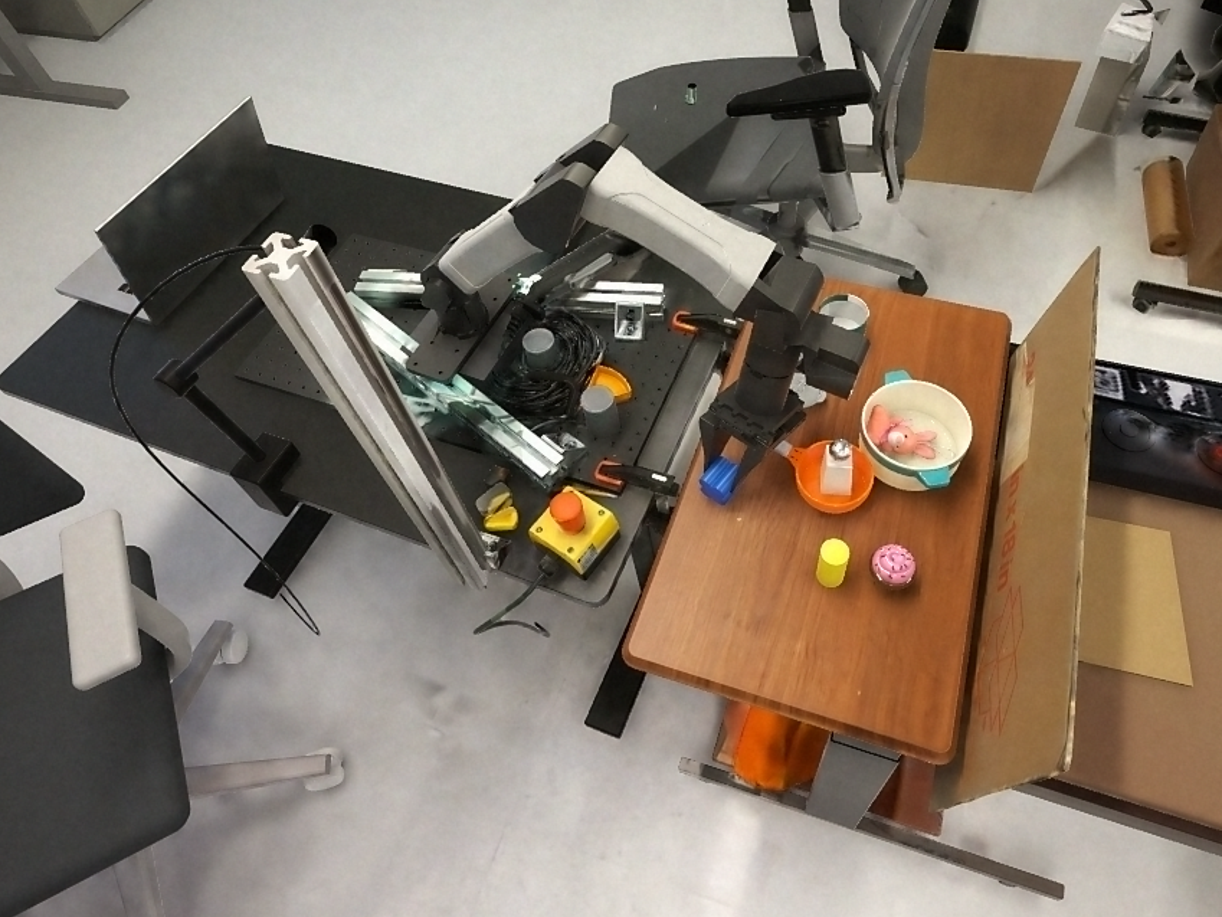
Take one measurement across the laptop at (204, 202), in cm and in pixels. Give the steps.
Real size ≈ 36.5 cm
Endpoints: (88, 303), (267, 148)
Size in the image = √((267 − 88)² + (303 − 148)²) = 237 px
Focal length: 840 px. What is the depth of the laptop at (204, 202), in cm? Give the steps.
Distance = focal length × real size ÷ size in the image = 840 × 36.5 ÷ 237 = 129.4 cm
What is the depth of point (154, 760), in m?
1.112
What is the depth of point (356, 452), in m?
1.119
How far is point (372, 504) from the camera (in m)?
1.070
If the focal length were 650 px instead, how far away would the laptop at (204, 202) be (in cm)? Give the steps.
Distance = focal length × real size ÷ size in the image = 650 × 36.5 ÷ 237 = 100.1 cm
